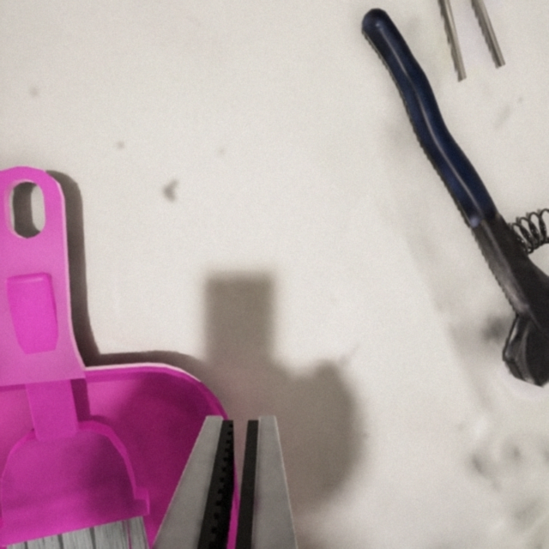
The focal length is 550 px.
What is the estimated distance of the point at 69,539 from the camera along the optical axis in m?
0.20

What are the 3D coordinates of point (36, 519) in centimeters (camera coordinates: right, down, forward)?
(-8.2, 8.4, 19.1)

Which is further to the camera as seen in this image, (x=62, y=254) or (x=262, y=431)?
(x=62, y=254)

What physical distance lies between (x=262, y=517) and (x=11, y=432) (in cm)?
13.1

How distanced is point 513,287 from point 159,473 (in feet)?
0.53

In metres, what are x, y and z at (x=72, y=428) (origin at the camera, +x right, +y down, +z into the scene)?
(-0.069, 0.052, 0.189)

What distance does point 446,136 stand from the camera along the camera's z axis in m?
0.22

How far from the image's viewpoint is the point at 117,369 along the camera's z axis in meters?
0.19

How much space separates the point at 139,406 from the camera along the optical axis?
20.9 cm

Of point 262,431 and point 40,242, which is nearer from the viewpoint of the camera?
point 262,431

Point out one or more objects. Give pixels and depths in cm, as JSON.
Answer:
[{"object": "long steel tweezers", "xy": [449, 20], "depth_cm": 22.5}, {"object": "blue handled tile nippers", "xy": [410, 75], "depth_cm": 22.0}]

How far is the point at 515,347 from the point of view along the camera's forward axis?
0.23 meters

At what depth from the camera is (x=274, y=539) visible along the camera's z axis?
10.2 centimetres

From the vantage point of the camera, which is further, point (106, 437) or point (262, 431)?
point (106, 437)

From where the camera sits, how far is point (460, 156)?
22.5 cm

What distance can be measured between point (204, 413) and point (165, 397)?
0.053 ft

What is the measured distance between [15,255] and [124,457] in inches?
3.12

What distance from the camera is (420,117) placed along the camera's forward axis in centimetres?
22.1
